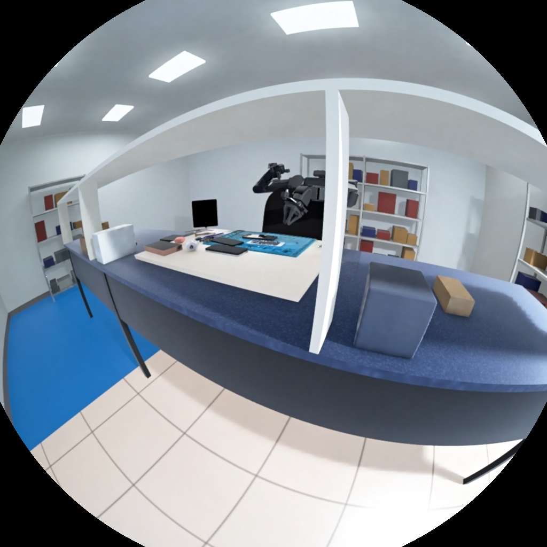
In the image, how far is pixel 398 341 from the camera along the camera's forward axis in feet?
1.062

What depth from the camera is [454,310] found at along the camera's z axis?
438 millimetres

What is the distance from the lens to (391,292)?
30.5 centimetres

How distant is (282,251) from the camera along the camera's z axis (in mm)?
804

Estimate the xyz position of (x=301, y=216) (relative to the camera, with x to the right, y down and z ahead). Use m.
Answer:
(0.126, -0.262, 0.921)

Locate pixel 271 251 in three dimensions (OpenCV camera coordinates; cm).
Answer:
(-0.9, -8.3, 79.8)

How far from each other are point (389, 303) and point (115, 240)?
1150 millimetres

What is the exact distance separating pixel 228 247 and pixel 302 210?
14.77 inches

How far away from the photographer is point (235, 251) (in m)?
0.775

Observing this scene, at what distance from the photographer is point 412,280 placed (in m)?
0.344

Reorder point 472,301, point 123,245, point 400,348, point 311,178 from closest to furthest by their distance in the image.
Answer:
point 400,348 → point 472,301 → point 123,245 → point 311,178

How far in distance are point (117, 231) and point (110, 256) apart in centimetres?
13.2

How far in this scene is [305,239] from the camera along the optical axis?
100.4 centimetres

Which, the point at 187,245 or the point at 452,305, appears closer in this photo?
the point at 452,305

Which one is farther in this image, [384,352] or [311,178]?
[311,178]

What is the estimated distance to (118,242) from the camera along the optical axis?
855 millimetres

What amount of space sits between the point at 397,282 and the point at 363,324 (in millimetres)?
99
